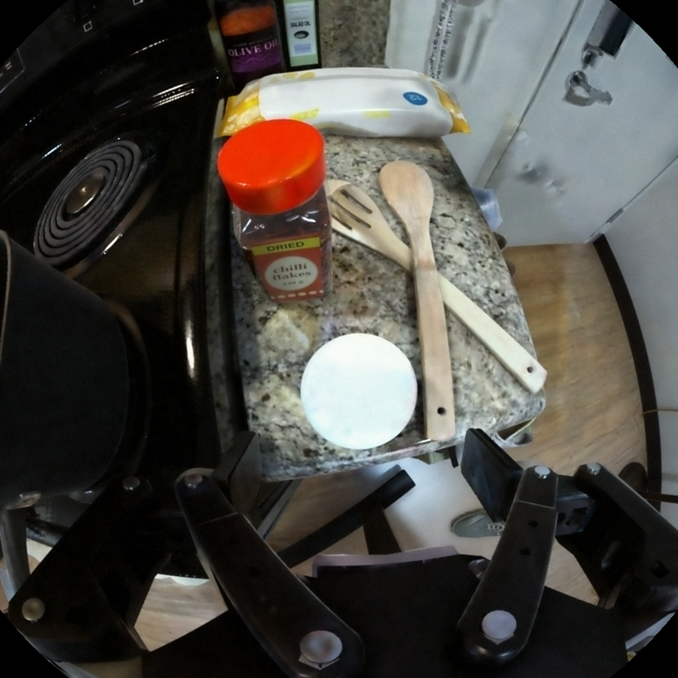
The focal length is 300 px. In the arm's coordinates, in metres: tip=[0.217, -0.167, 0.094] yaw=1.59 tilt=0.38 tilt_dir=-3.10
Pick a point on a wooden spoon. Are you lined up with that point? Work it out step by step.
Wooden spoon: pixel (435, 372)
Where the gripper would land: (358, 436)
Offset right in the picture ≈ 0.067 m
Offset up in the picture ≈ 0.043 m
Picture right, in the arm's axes = (cos(yaw), sin(yaw)) = (cos(1.59), sin(1.59)) = (-0.019, 1.000)
Picture up, in the arm's axes = (-sin(yaw), cos(yaw)) = (-1.000, -0.019)
Move = offset right × picture right + offset up × picture up = 0.067 × (-0.019, 1.000) + 0.043 × (-1.000, -0.019) = (-0.044, 0.066) m
Goal = tip + move = (0.217, -0.167) + (-0.044, 0.066) = (0.173, -0.101) m
Length of the move = √((-0.044)² + 0.066²) = 0.079 m
Lined up (within 0.02 m)? 0.079 ≥ 0.02, so no
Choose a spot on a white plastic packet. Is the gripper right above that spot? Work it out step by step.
White plastic packet: pixel (335, 104)
Where the gripper would land: (358, 436)
Offset right in the picture ≈ -0.016 m
Offset up in the picture ≈ 0.329 m
Picture right, in the arm's axes = (cos(yaw), sin(yaw)) = (cos(1.59), sin(1.59)) = (-0.019, 1.000)
Picture up, in the arm's axes = (-sin(yaw), cos(yaw)) = (-1.000, -0.019)
Move = offset right × picture right + offset up × picture up = -0.016 × (-0.019, 1.000) + 0.329 × (-1.000, -0.019) = (-0.329, -0.022) m
Goal = tip + move = (0.217, -0.167) + (-0.329, -0.022) = (-0.112, -0.189) m
Length of the move = √((-0.329)² + (-0.022)²) = 0.330 m
Lined up (within 0.02 m)? 0.330 ≥ 0.02, so no
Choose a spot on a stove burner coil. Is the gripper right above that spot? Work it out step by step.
Stove burner coil: pixel (104, 190)
Where the gripper would land: (358, 436)
Offset right in the picture ≈ -0.268 m
Offset up in the picture ≈ 0.224 m
Picture right, in the arm's axes = (cos(yaw), sin(yaw)) = (cos(1.59), sin(1.59)) = (-0.019, 1.000)
Picture up, in the arm's axes = (-sin(yaw), cos(yaw)) = (-1.000, -0.019)
Move = offset right × picture right + offset up × picture up = -0.268 × (-0.019, 1.000) + 0.224 × (-1.000, -0.019) = (-0.219, -0.272) m
Goal = tip + move = (0.217, -0.167) + (-0.219, -0.272) = (-0.002, -0.439) m
Length of the move = √((-0.219)² + (-0.272)²) = 0.349 m
Lined up (within 0.02 m)? 0.349 ≥ 0.02, so no
